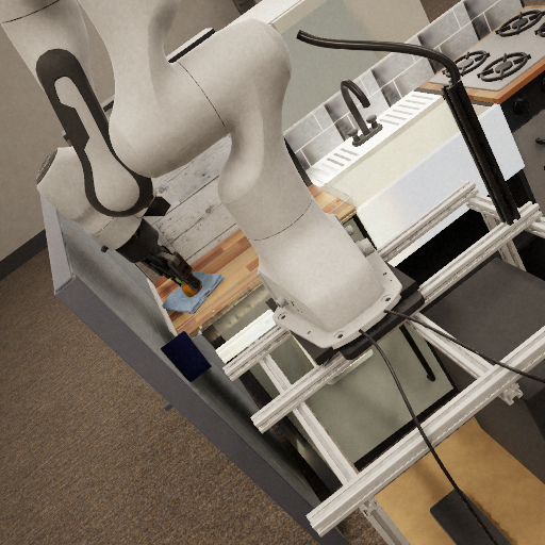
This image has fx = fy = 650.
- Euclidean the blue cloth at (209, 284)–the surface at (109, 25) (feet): 1.8
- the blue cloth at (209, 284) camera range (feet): 4.0
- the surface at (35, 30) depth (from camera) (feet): 2.9
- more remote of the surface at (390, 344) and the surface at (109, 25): surface at (390, 344)
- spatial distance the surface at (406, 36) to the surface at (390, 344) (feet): 3.8
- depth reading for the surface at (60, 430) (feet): 7.4
